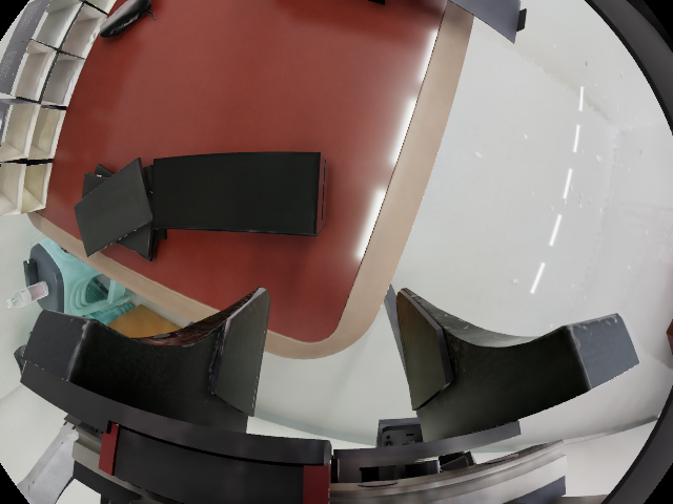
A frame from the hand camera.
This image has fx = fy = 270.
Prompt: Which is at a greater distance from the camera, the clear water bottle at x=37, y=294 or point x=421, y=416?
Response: The clear water bottle at x=37, y=294

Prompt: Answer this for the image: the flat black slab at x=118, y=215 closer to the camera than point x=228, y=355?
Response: No

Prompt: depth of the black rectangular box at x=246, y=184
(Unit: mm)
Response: ~231 mm

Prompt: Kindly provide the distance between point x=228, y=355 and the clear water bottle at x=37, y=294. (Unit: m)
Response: ~1.232 m

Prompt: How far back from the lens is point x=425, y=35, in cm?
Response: ~26.8 cm

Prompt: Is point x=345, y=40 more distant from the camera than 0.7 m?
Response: No

